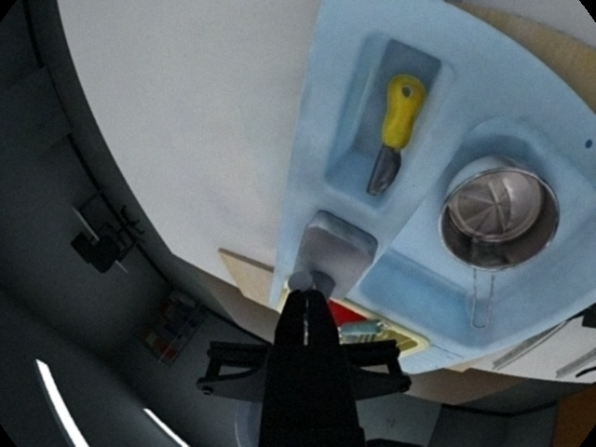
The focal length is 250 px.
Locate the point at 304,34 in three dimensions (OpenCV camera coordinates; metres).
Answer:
(0.006, -0.163, 0.171)

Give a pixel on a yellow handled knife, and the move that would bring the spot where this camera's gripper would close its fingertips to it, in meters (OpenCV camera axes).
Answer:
[401, 132], offset (0.057, -0.105, -0.026)

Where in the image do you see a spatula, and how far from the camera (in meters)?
(348, 326), 0.249 meters

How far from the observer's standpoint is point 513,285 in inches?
7.31

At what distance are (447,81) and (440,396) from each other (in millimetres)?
1131

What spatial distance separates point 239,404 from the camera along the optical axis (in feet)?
0.419

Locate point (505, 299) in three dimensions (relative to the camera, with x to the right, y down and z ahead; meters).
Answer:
(0.224, 0.082, 0.193)

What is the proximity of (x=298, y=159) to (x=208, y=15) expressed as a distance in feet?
0.681

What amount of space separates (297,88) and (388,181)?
0.444 ft

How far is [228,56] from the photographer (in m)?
0.215

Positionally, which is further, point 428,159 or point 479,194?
point 479,194

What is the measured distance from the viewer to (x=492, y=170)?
117mm

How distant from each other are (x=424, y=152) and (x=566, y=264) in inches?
7.36

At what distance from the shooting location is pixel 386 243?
16.0 cm

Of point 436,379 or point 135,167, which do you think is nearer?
point 135,167

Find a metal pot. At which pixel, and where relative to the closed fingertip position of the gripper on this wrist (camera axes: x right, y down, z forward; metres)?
[484, 216], offset (0.153, -0.059, 0.013)

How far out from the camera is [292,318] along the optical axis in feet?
0.400

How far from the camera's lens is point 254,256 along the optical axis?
0.498m

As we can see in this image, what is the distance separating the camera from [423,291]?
0.780 ft

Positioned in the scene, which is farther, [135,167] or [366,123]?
[135,167]
